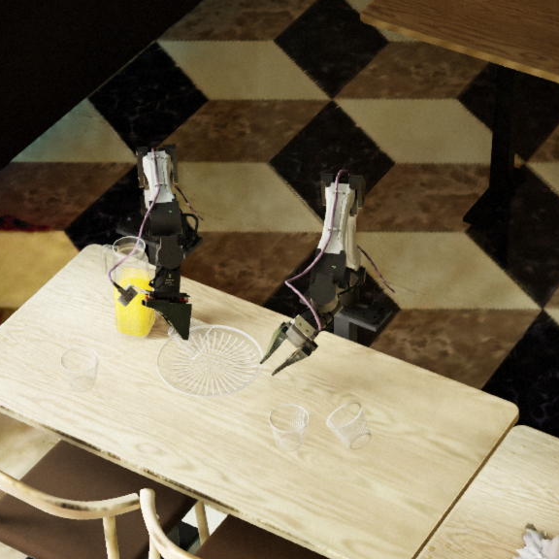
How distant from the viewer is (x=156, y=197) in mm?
4280

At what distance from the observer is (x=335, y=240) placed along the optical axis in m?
4.168

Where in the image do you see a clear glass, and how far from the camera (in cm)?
(195,346), 425.1 cm

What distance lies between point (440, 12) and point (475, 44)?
0.195 meters

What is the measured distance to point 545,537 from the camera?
401.4cm

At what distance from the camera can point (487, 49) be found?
547.5 centimetres

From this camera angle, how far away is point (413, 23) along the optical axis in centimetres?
558.8

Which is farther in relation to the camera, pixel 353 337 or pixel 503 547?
pixel 353 337

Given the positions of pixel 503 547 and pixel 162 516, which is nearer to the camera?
pixel 503 547

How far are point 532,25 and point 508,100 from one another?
38.8 centimetres

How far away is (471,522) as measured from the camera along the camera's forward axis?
4.082 metres

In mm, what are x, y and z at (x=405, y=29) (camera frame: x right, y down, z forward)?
(363, -722, 5569)

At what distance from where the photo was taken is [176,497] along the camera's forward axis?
14.795 ft

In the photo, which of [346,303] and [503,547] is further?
[346,303]

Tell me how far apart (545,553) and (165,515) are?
3.132 feet

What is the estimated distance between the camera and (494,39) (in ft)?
18.101

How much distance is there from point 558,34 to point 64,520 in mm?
2104

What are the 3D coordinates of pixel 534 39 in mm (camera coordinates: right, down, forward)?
(729, -687, 5513)
